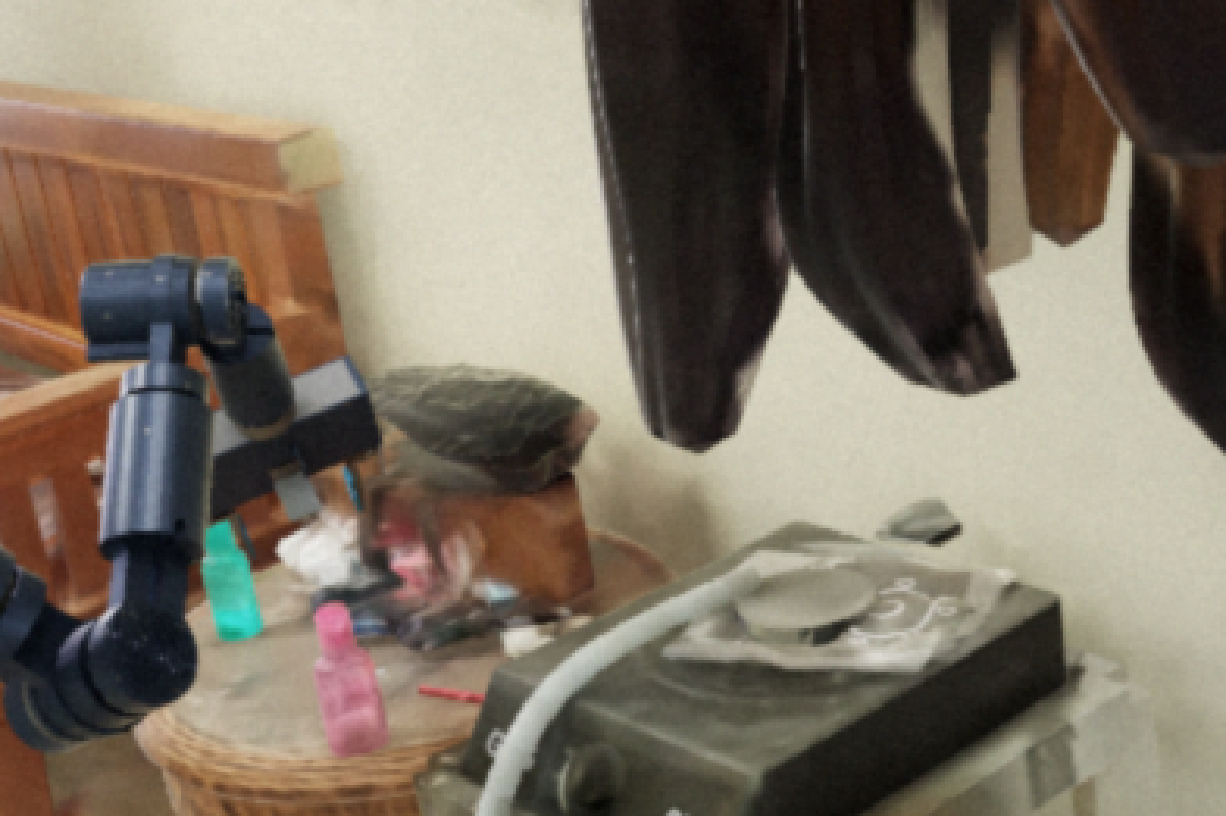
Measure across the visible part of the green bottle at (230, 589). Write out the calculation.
Actual size: about 11.1 cm
Edges: (216, 531), (243, 640)
Apparent size = sqrt((243 - 216)^2 + (640 - 531)^2) = 112 px
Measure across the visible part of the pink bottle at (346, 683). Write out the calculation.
Actual size: about 10.6 cm
Edges: (335, 634), (362, 752)
Apparent size = sqrt((362 - 335)^2 + (752 - 634)^2) = 121 px
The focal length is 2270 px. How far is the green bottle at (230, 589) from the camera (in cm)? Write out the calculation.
Distance from the camera = focal length * actual size / apparent size = 2270 * 11.1 / 112 = 225.0 cm
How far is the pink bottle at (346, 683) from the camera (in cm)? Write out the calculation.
Distance from the camera = focal length * actual size / apparent size = 2270 * 10.6 / 121 = 198.9 cm
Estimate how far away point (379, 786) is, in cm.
189.4
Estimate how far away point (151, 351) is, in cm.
161.8
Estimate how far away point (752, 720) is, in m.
1.629
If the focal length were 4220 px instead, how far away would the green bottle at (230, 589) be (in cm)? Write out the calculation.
Distance from the camera = focal length * actual size / apparent size = 4220 * 11.1 / 112 = 418.2 cm
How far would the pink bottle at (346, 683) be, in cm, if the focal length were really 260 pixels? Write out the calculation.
Distance from the camera = focal length * actual size / apparent size = 260 * 10.6 / 121 = 22.8 cm
